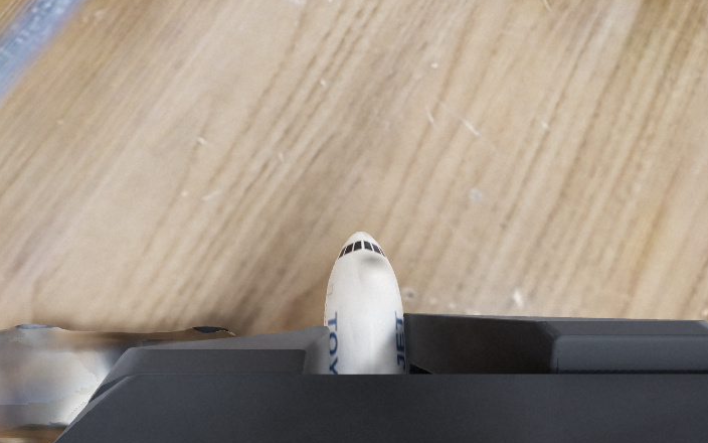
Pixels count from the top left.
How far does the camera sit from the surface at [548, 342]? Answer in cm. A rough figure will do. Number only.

5

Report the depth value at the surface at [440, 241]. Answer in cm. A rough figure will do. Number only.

21

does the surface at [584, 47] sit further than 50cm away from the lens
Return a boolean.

False

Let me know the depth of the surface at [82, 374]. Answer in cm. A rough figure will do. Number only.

17

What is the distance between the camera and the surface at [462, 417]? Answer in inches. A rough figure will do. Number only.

2

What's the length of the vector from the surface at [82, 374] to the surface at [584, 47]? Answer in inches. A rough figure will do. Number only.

9

